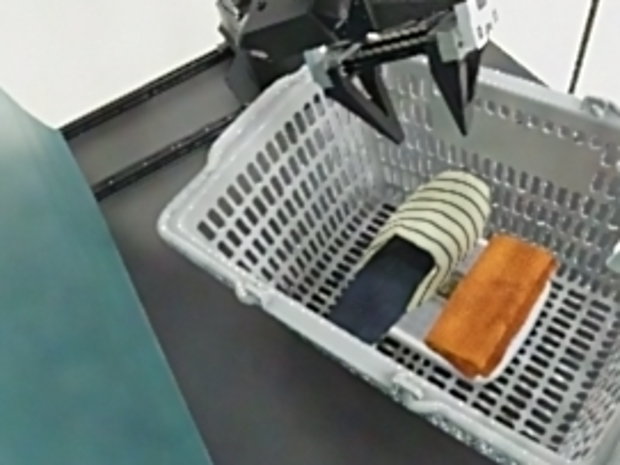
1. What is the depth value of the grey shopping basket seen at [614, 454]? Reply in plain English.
It's 358 mm away.
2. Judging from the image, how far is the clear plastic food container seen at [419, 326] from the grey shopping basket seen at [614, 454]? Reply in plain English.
276 mm or so.
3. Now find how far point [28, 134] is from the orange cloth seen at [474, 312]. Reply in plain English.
~699 mm
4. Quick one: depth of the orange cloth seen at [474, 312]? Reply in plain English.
Maybe 585 mm.
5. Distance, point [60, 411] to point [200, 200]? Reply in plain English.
It comes to 232 mm.
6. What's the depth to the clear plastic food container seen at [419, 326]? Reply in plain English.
620 mm or so.
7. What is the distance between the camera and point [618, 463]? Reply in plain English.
Its depth is about 353 mm.
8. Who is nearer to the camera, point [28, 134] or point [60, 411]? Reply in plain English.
Point [60, 411] is nearer the lens.
